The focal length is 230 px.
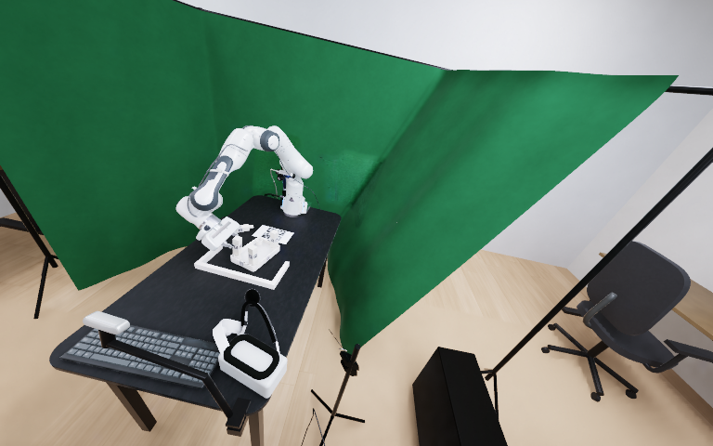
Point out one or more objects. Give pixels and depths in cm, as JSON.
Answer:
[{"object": "headset", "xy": [248, 370], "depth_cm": 68.4}]

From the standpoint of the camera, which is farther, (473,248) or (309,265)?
(309,265)

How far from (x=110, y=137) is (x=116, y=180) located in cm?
28.9

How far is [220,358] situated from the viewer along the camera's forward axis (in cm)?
71.1

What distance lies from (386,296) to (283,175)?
38.30 inches

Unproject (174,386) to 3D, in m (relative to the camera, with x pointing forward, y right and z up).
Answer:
(0.693, -0.555, -0.498)

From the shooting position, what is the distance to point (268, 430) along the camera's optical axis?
3.933 feet

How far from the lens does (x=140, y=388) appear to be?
67.6 centimetres

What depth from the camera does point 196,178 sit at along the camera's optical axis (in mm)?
1939

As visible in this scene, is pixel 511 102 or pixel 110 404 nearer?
pixel 511 102

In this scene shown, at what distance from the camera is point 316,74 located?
164.9 centimetres

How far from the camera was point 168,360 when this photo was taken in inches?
21.78

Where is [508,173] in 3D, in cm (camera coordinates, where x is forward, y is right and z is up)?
(98.4, 65.5, 21.4)

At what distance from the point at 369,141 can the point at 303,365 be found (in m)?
1.69

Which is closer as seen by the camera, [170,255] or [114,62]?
[114,62]

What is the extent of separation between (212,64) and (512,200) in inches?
84.08

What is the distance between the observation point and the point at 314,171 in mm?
2020

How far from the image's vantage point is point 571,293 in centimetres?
104.4
